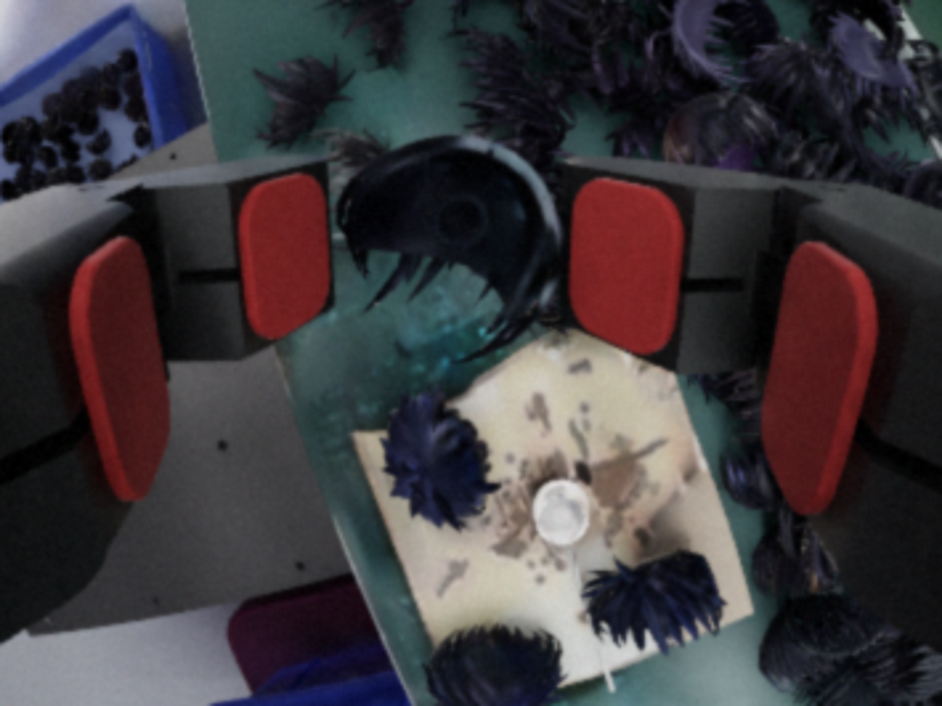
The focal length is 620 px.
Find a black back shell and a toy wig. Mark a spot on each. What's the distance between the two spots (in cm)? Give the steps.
Black back shell: at (444, 200), depth ≈ 15.5 cm
Toy wig: at (444, 452), depth ≈ 25.6 cm
Offset across the image ≈ 9.4 cm
Depth offset = 25.6 - 15.5 = 10.1 cm
Distance = √(offset across the image² + depth offset²) = √(9.4² + 10.1²) = 13.8 cm
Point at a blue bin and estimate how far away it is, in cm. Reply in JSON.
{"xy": [168, 107], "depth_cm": 108.5}
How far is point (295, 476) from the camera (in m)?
0.583
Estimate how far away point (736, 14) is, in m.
0.286
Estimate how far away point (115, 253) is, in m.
0.074
